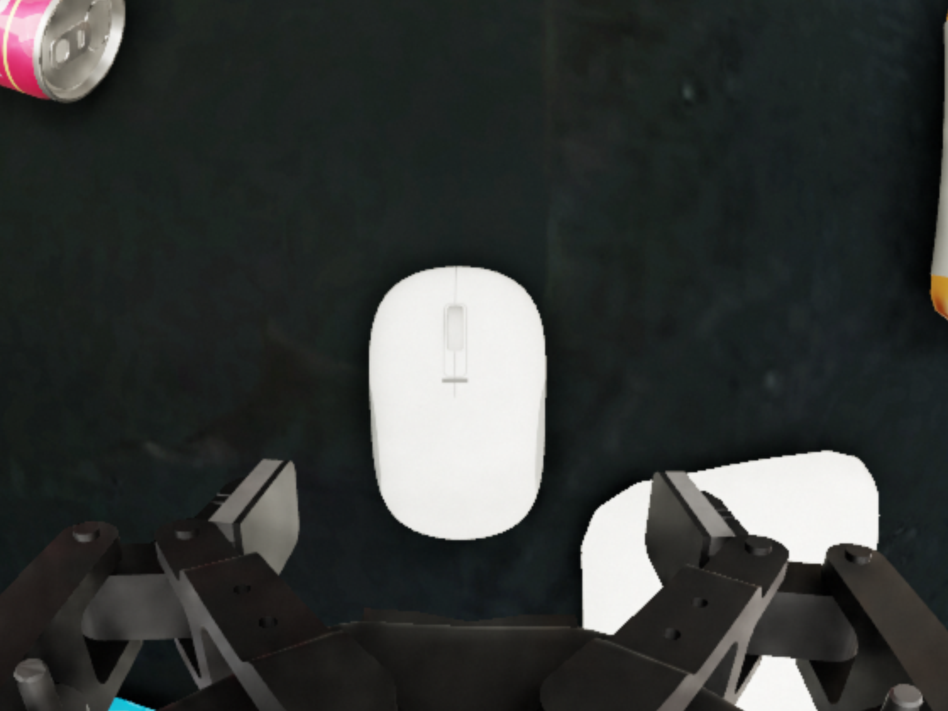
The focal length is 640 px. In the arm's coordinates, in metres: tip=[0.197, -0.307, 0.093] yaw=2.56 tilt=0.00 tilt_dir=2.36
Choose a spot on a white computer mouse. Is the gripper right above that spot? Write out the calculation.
White computer mouse: pixel (449, 440)
Where the gripper would land: (474, 435)
Offset right in the image ~ -0.008 m
Offset up in the image ~ -0.002 m
Image right, in the arm's axes = (cos(yaw), sin(yaw)) = (cos(2.56), sin(2.56)) = (-0.836, 0.549)
Image up, in the arm's axes = (-sin(yaw), cos(yaw)) = (-0.549, -0.836)
Move = offset right * image right + offset up * image up = -0.008 * (-0.836, 0.549) + (-0.002) * (-0.549, -0.836) = (0.008, -0.003) m
New position = tip + move = (0.197, -0.307) + (0.008, -0.003) = (0.205, -0.310) m
Length of the move = sqrt(0.008**2 + (-0.003)**2) = 0.009 m
Lined up (within 0.02 m)? 0.009 < 0.02, so yes
